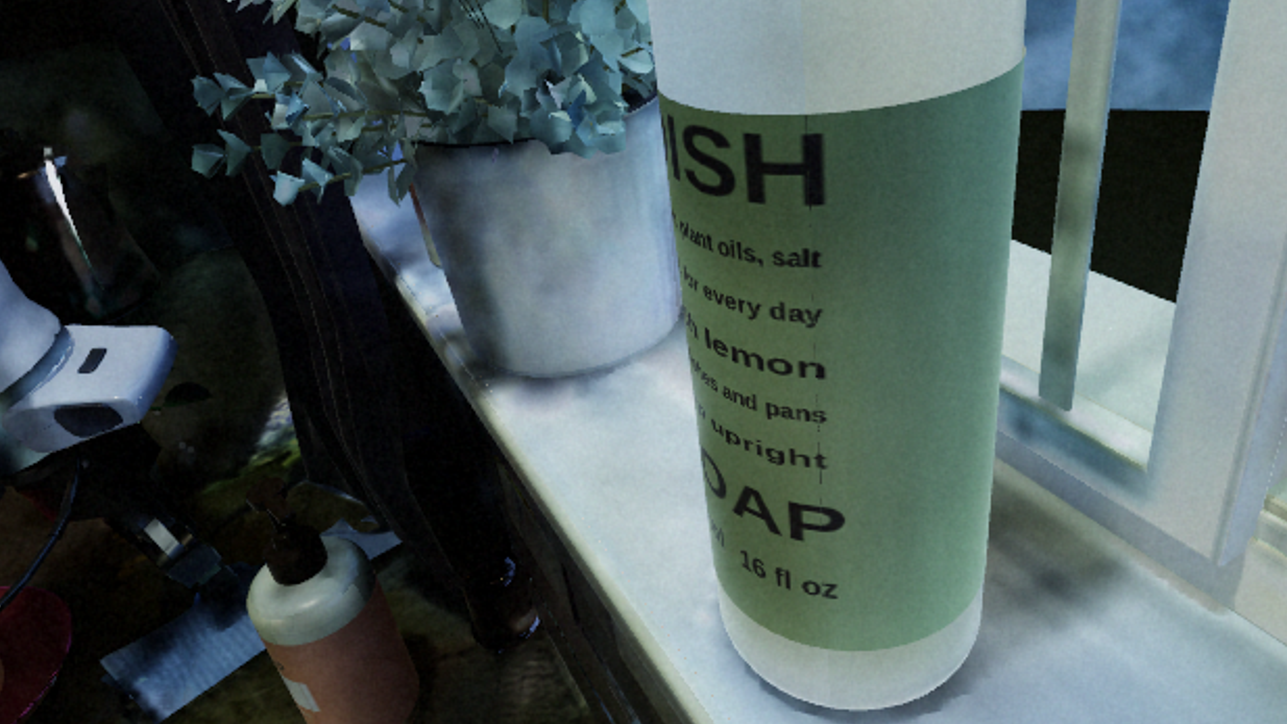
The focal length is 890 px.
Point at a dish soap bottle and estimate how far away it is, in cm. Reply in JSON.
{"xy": [852, 199], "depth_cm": 13.6}
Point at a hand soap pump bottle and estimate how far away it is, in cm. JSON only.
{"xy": [305, 629], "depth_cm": 46.4}
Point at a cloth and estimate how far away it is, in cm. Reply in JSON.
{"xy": [213, 641], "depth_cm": 60.8}
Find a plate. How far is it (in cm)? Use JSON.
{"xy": [23, 622], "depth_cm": 65.5}
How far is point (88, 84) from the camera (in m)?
1.094
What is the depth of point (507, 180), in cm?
29.4
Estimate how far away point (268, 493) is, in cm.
45.3
